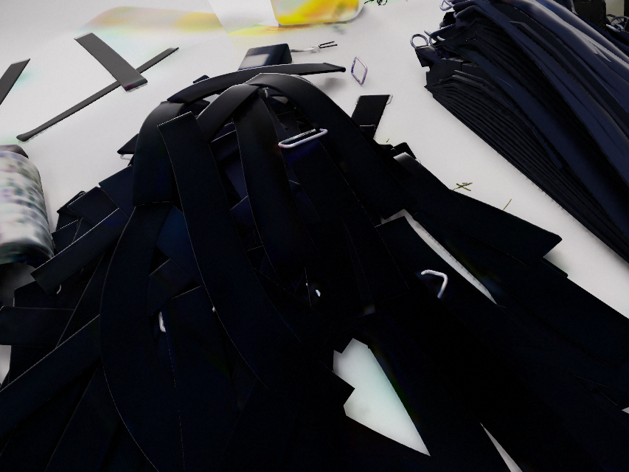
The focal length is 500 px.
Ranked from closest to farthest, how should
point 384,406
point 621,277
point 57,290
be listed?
point 384,406 → point 621,277 → point 57,290

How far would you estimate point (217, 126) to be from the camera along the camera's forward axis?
0.49 meters

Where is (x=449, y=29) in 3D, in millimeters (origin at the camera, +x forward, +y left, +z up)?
(518, -142, 217)

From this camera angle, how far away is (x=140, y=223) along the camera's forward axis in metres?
0.46

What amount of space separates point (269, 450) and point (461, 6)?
42.9 cm

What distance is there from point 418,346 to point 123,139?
52.7 centimetres

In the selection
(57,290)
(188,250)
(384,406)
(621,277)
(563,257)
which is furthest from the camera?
(57,290)

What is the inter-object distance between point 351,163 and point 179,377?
0.24 m

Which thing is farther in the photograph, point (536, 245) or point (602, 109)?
point (536, 245)

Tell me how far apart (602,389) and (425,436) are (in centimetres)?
11.5

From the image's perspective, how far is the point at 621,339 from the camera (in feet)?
1.04

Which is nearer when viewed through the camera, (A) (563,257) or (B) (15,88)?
(A) (563,257)

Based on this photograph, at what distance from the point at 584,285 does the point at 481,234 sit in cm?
8.5

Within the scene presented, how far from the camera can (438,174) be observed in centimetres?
49.5

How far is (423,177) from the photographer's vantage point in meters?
0.47

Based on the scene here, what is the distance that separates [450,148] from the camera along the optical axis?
0.52 m

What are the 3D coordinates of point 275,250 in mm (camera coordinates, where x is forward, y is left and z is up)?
(405, 31, -12)

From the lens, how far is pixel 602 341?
31.9 cm

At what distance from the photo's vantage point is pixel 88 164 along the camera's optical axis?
2.187 ft

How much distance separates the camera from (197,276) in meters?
0.41

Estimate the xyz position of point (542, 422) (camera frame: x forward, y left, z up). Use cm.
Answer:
(29.6, -13.8, -11.3)

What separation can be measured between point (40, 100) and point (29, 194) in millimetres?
406

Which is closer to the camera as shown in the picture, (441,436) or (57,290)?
(441,436)
